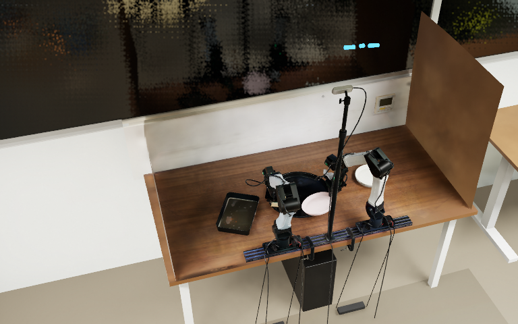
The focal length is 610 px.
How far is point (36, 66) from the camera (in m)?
2.941
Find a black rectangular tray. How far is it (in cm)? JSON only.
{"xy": [230, 214], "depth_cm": 324.2}
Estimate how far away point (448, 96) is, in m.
3.225
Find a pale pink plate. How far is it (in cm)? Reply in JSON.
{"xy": [319, 200], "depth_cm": 328.0}
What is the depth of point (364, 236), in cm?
312.9
